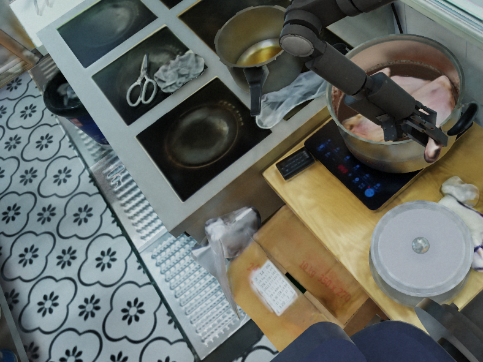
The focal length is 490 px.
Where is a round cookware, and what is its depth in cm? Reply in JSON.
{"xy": [410, 244], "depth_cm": 110.6}
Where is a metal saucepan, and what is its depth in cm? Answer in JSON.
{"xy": [251, 41], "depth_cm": 152.0}
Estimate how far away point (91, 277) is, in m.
2.18
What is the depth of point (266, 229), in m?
1.41
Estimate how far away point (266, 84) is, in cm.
137.9
